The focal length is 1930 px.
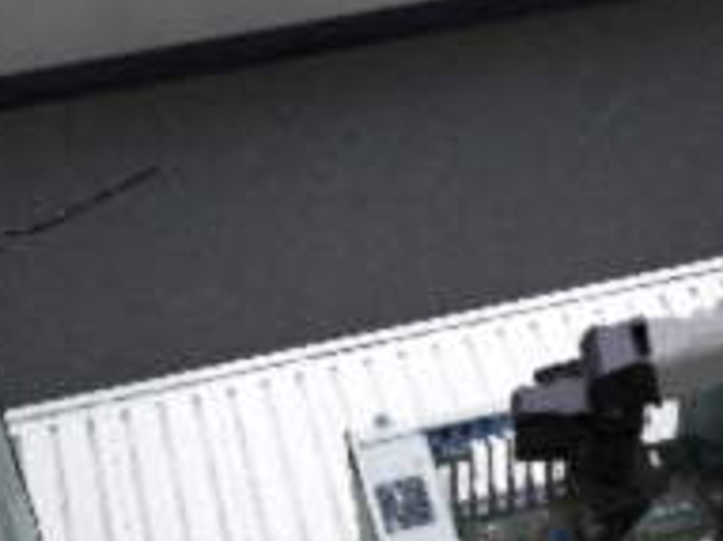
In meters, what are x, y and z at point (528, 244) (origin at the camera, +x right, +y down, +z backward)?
(0.315, -0.050, -3.654)

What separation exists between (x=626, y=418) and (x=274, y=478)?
55.8 cm

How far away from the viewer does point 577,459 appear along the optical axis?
6.015 ft

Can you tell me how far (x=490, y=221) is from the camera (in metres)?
3.713

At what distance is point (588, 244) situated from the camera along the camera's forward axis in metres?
3.639

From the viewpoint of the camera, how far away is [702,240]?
3619mm

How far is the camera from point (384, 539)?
1825 mm

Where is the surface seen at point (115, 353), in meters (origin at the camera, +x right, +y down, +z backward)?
(-0.436, 0.149, -3.527)

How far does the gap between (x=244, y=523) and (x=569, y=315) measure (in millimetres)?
472

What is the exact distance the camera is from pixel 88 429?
2.233 m

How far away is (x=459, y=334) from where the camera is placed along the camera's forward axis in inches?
89.63

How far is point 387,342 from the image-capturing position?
2.293 meters

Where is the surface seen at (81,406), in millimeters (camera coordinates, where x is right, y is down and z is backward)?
(-316, 155, -2249)

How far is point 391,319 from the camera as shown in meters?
3.530

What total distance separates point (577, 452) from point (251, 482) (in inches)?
17.86
